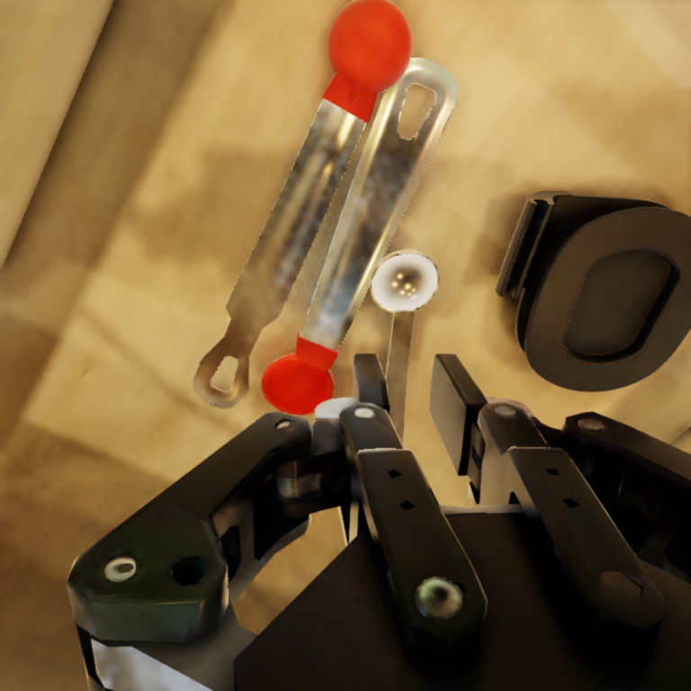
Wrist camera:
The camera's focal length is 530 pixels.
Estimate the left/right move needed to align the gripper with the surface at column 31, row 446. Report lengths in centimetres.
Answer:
13.5 centimetres to the left
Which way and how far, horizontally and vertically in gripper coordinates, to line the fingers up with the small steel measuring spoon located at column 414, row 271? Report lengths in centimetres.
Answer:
0.4 centimetres to the right / 3.3 centimetres up
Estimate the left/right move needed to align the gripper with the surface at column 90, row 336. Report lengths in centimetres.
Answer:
10.3 centimetres to the left
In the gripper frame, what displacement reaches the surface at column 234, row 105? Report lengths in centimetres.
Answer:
4.8 centimetres to the left / 8.1 centimetres up / 0.6 centimetres forward
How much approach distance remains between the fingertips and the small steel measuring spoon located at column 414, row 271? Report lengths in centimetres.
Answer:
1.1 centimetres
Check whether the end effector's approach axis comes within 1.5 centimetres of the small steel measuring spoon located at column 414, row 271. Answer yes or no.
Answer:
no
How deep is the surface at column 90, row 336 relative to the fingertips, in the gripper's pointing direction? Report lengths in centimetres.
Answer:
1.7 centimetres
